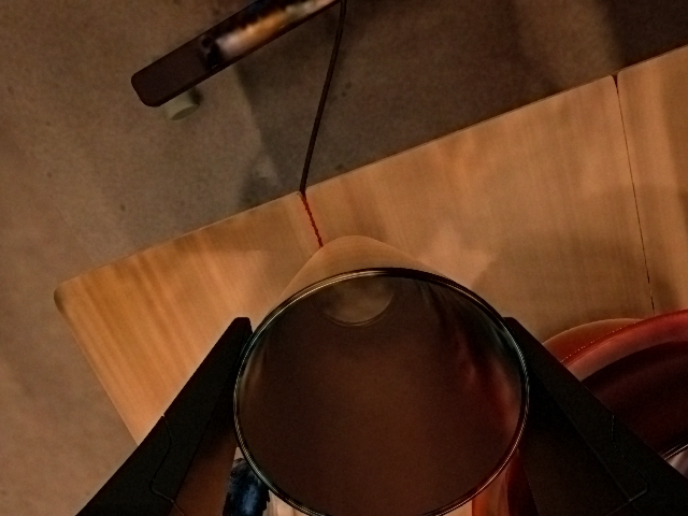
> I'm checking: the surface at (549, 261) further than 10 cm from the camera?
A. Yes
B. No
A.
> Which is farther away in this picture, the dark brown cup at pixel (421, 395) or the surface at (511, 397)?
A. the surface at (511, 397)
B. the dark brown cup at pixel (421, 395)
B.
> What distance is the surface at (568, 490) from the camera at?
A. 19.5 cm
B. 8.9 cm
B.
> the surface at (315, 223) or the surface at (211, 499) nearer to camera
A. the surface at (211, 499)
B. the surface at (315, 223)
A.
